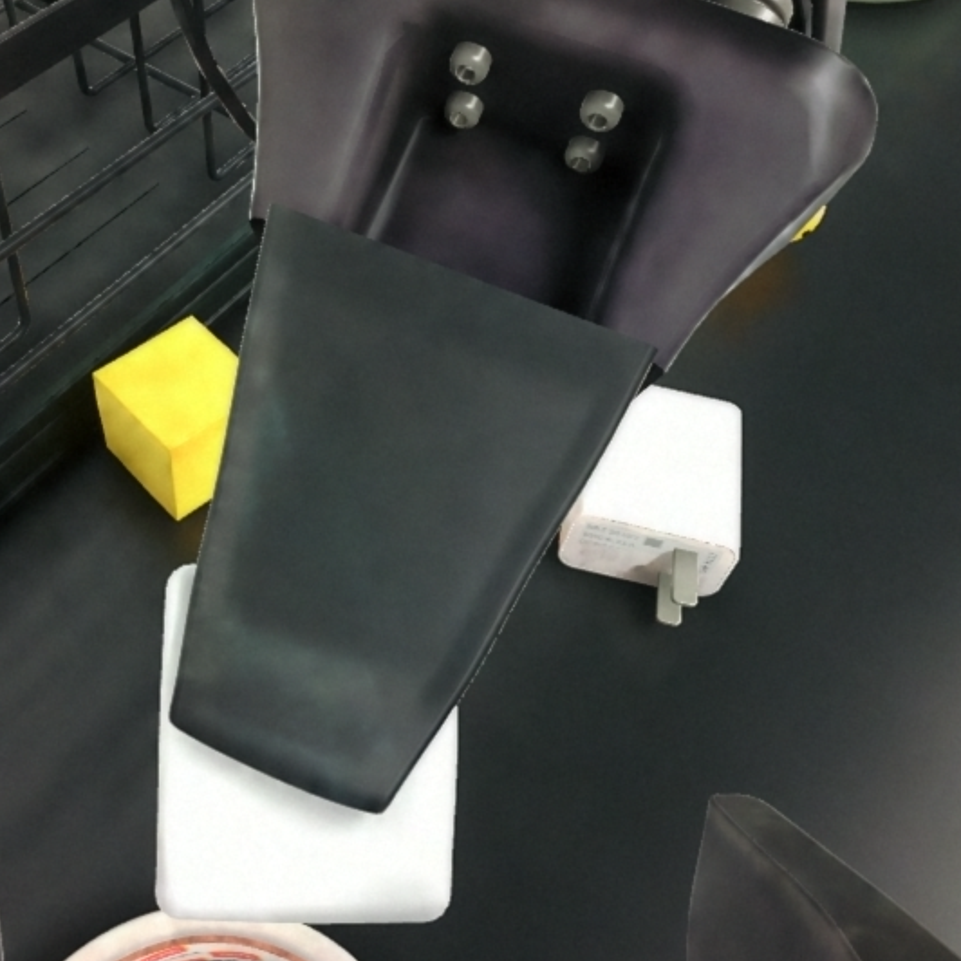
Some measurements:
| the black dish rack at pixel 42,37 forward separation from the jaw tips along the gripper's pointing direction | 16 centimeters. |
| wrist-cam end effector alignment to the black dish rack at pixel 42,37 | 7 centimeters left; 9 centimeters up. |
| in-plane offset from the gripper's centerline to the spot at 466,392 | 1 centimeter right; 4 centimeters up. |
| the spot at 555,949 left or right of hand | Right. |
